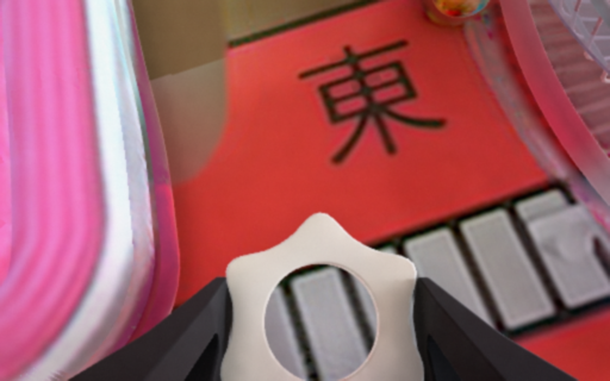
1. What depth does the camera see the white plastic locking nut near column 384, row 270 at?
Approximately 110 millimeters
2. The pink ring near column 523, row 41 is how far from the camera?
Approximately 163 millimeters
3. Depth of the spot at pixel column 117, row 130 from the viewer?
Approximately 153 millimeters
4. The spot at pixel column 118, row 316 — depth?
Approximately 130 millimeters
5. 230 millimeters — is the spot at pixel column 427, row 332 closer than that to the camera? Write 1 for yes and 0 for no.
1
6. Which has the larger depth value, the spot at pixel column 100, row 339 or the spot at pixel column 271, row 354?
The spot at pixel column 100, row 339
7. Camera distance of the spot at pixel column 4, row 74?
Approximately 145 millimeters
